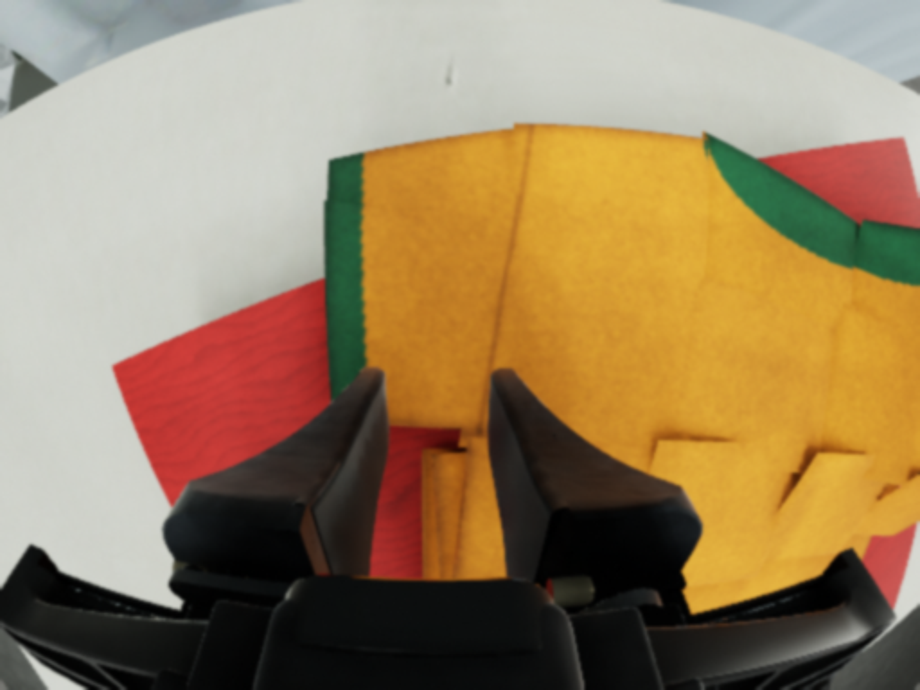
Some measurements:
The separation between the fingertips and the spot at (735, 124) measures 0.282 metres.
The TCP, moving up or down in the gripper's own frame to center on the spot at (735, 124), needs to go 0.094 metres up.
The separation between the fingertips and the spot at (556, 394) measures 0.055 metres.
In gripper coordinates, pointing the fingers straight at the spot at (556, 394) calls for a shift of 0.042 metres right and 0.020 metres down.
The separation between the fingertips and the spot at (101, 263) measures 0.247 metres.
